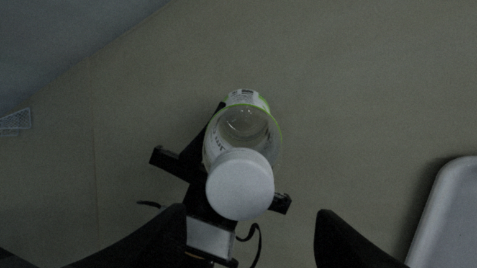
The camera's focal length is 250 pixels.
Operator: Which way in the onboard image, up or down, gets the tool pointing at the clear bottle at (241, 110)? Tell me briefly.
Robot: The gripper should go up.
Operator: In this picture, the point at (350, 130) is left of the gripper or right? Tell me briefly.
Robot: The answer is right.
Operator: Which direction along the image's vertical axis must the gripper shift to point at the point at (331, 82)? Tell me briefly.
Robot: Needs to go up.
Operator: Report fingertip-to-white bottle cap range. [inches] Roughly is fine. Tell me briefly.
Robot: roughly 1 inch
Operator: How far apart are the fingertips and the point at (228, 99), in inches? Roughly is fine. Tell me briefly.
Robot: Close to 8 inches.
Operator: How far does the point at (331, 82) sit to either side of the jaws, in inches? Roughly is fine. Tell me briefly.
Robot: That's 4 inches to the right.
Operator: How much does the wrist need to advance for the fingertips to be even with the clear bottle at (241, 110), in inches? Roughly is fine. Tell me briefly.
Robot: The clear bottle at (241, 110): 4 inches.
